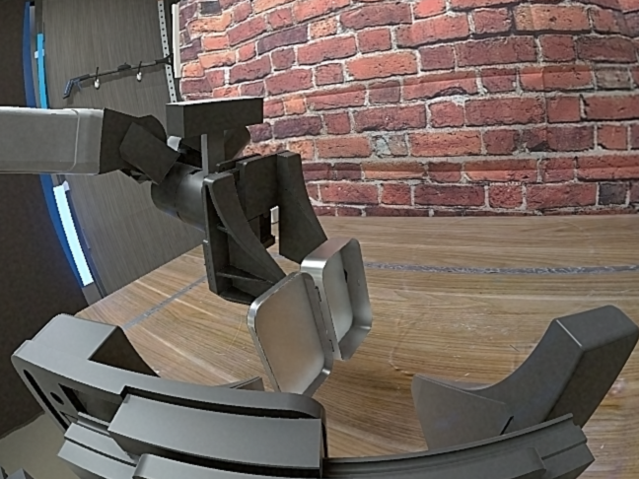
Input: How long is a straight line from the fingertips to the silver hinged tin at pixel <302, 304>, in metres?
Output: 0.079 meters
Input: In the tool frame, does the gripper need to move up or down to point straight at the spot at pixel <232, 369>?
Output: down
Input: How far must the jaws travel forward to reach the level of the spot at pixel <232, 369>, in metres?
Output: 0.205 meters
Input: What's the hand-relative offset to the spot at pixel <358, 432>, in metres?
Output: right by 0.024 meters, down by 0.188 meters and forward by 0.085 meters
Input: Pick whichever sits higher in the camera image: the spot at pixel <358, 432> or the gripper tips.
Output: the gripper tips
